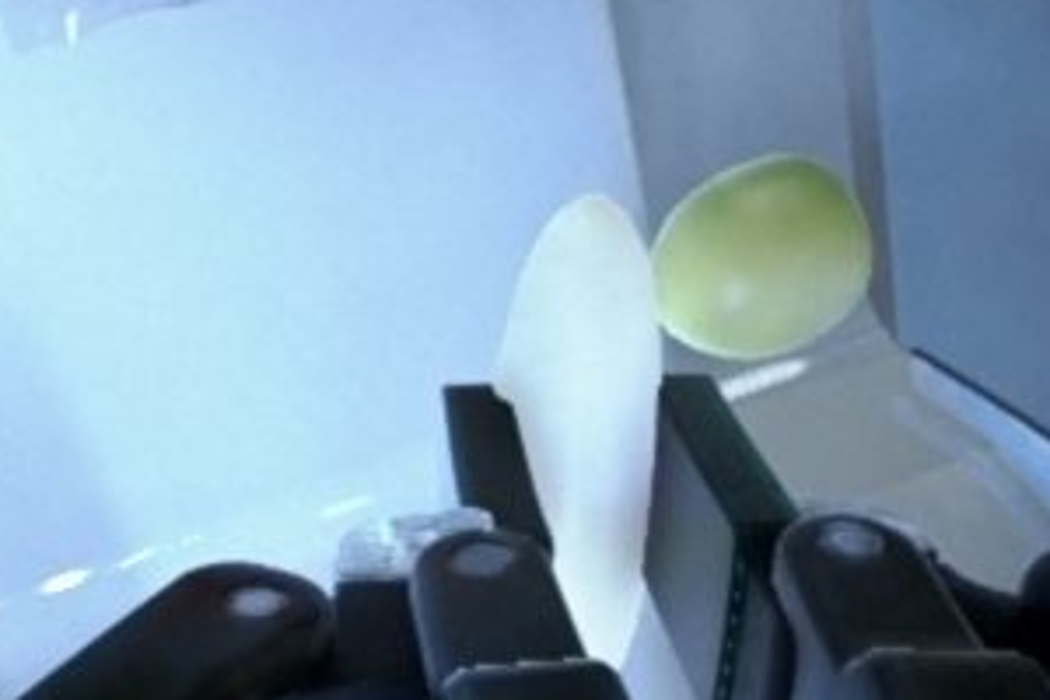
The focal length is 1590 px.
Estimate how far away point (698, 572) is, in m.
0.15
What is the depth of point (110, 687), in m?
0.11
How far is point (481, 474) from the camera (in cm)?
14.8
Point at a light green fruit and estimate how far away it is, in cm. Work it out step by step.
Position in the image: (803, 250)
Edges: (716, 178), (800, 346)
Span in pixels = sqrt((800 - 716)^2 + (346 - 178)^2) = 188 px
Physical span ≈ 3.8 cm
Distance = focal length * physical span / span in pixels = 1590 * 3.8 / 188 = 32.1 cm
